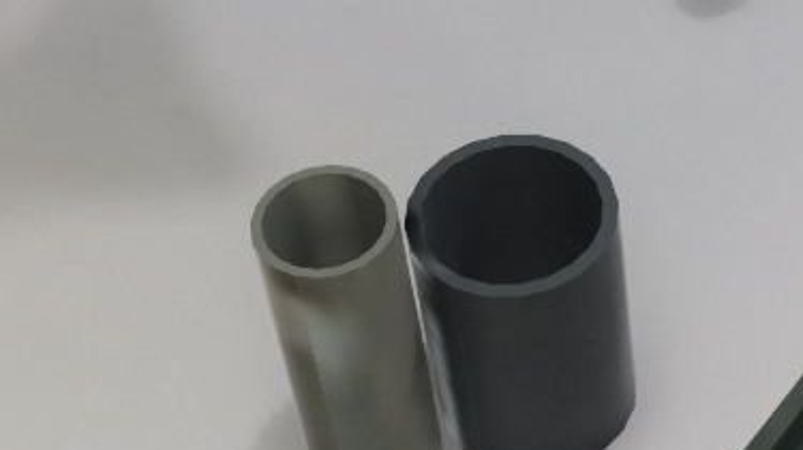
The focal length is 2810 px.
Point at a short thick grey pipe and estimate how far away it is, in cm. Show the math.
Location: (540, 378)
Opposite edges: (424, 323), (627, 284)
Span in pixels = √((627 − 424)² + (323 − 284)²) = 207 px
Real span ≈ 4.0 cm
Distance from the camera = focal length × real span / span in pixels = 2810 × 4.0 / 207 = 54.3 cm
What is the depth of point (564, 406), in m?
0.550
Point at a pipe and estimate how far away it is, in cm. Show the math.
Location: (352, 228)
Opposite edges: (282, 355), (420, 327)
Span in pixels = √((420 − 282)² + (355 − 327)²) = 141 px
Real span ≈ 2.7 cm
Distance from the camera = focal length × real span / span in pixels = 2810 × 2.7 / 141 = 53.8 cm
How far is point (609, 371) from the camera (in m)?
0.553
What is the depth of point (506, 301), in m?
0.522
